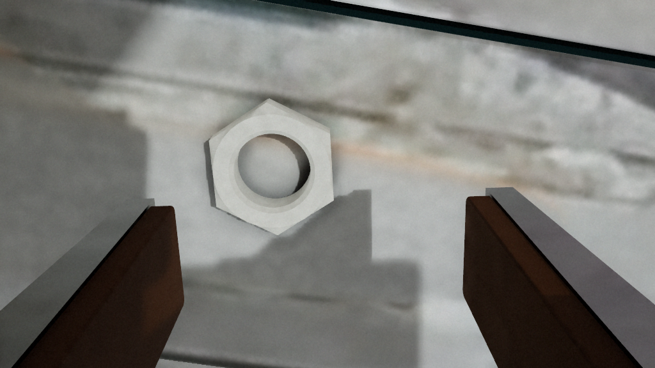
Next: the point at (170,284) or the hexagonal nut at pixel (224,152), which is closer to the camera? That would be the point at (170,284).
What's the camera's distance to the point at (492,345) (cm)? Approximately 7 cm.
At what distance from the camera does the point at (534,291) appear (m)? Estimated at 0.06 m.
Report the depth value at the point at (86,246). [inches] The camera is 3 in from the point at (86,246).
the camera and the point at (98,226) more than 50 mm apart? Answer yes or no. yes
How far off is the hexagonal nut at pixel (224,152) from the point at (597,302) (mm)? Straight line: 82 mm.
